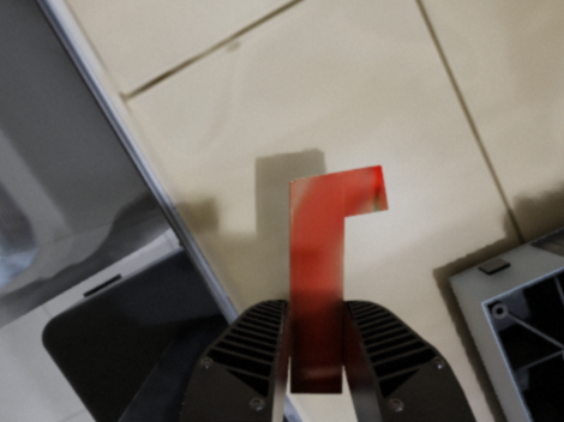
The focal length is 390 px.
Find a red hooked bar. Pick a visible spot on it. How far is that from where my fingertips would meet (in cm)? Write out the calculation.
Where the fingertips would meet: pixel (315, 322), depth ≈ 15.3 cm
Red hooked bar: pixel (325, 198), depth ≈ 14.1 cm
Forward = object depth - fingertip depth = 14.1 - 15.3 = -1.2 cm
Right of the fingertips ≈ 0.3 cm
Down from the fingertips ≈ -4.7 cm
Distance = √(forward² + right² + down²) = √((-1.2)² + 0.3² + (-4.7)²) = 4.9 cm
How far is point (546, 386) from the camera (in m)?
0.23
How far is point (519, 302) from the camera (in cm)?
22.9
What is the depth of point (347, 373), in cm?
14.1
